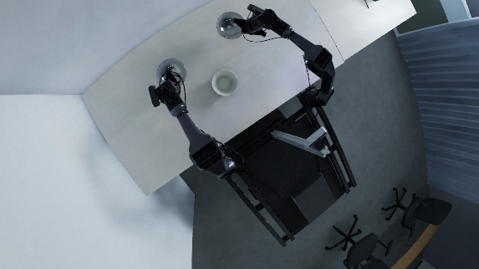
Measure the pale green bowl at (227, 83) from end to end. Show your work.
Actual size ≈ 13.4 cm
Opposite edges: (224, 69), (224, 96)
Apparent size = 96 − 69 = 27 px
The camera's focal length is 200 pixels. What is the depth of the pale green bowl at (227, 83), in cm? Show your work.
Distance from the camera = focal length × actual size ÷ apparent size = 200 × 13.4 ÷ 27 = 99.3 cm
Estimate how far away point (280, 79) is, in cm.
104.2
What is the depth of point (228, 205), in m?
1.884
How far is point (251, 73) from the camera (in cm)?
100.3
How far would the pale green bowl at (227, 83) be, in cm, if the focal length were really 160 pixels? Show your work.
Distance from the camera = focal length × actual size ÷ apparent size = 160 × 13.4 ÷ 27 = 79.4 cm
